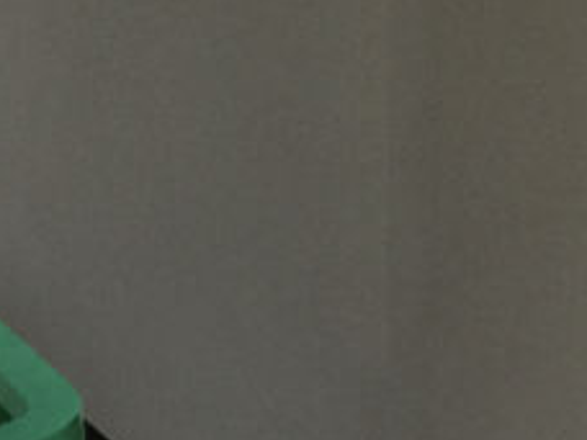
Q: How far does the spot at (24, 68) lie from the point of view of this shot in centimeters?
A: Roughly 29.2 centimetres.
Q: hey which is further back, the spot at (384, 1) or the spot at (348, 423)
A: The spot at (348, 423).
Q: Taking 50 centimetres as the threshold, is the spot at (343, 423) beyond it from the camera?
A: No.
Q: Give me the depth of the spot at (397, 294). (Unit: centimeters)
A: Roughly 17.9 centimetres.
